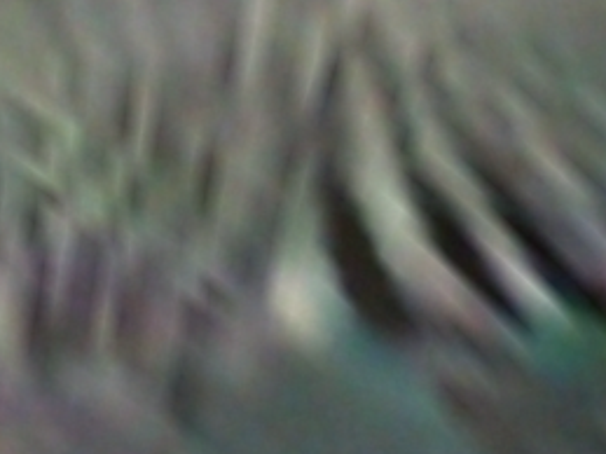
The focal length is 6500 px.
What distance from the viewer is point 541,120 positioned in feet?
1.778

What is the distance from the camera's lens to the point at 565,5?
1.756 feet

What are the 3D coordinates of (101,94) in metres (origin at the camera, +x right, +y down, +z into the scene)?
(-0.018, -0.012, 0.586)

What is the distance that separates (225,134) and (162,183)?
0.58 inches

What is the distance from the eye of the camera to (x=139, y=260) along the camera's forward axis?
1.973 feet

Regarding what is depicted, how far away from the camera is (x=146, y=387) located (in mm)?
615

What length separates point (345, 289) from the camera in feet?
1.891

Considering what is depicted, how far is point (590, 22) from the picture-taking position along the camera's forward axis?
534 millimetres

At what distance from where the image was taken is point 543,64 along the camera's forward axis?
539 millimetres

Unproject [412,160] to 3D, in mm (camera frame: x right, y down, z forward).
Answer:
(9, -6, 558)

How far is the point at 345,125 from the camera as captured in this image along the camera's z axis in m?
0.562

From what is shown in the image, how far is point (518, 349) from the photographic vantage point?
1.830ft

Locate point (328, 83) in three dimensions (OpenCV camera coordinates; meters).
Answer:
(0.002, -0.012, 0.560)
